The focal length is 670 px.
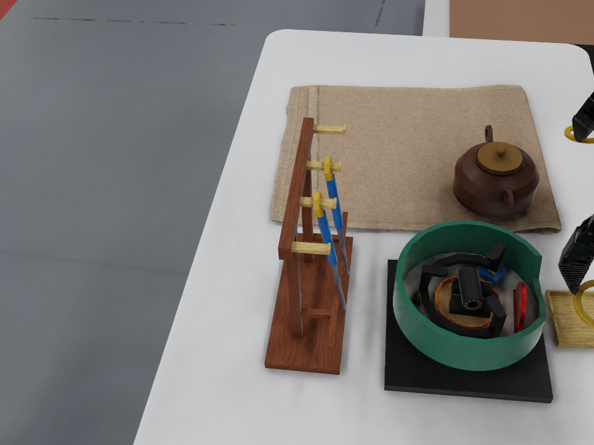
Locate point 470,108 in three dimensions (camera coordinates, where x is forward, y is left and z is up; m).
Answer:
(1.121, -0.290, 0.190)

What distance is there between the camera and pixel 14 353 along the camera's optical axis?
1.78 meters

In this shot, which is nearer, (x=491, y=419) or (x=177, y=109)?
(x=491, y=419)

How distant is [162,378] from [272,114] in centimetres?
51.1

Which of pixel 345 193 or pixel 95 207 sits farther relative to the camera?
pixel 95 207

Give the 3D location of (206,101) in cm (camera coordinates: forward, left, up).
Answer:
(246.4, 33.0, 44.2)

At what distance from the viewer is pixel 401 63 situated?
1.23 m

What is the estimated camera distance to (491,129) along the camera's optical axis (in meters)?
0.97

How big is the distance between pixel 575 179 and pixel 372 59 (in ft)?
1.42

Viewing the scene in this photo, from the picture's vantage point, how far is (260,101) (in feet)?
3.83

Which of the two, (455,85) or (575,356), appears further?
(455,85)

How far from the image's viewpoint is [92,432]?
1620mm

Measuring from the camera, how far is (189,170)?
7.285 ft

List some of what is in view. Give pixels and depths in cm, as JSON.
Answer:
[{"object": "long thin utensil", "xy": [338, 215], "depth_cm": 78.6}, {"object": "kettle", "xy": [505, 174], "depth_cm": 90.9}, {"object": "trivet", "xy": [428, 272], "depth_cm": 76.5}, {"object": "peg stand", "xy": [307, 272], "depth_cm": 89.5}, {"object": "charcoal", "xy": [465, 275], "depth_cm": 77.3}]

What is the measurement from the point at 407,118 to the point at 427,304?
1.395ft

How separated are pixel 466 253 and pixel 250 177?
359mm

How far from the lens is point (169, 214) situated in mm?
2090

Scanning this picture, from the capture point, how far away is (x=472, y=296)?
752 mm
